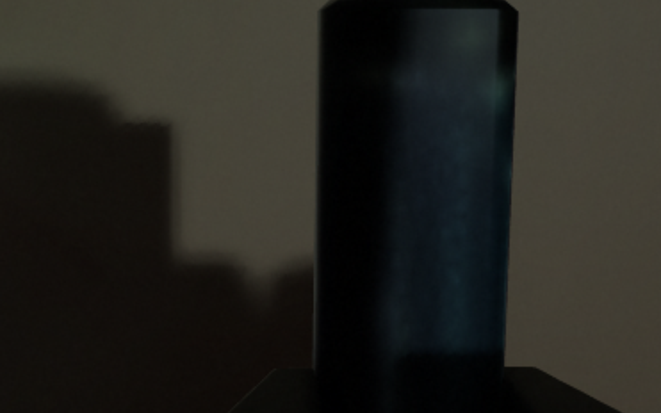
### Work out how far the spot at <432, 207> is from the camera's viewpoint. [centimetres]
Roughly 9.7 centimetres.

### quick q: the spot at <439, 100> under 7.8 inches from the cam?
Yes.

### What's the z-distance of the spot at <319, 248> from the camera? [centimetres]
Roughly 9.9 centimetres.

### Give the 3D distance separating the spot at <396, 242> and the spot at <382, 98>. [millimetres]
Roughly 13 millimetres.

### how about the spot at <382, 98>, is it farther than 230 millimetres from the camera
No.

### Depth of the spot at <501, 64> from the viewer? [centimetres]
Roughly 9.6 centimetres.

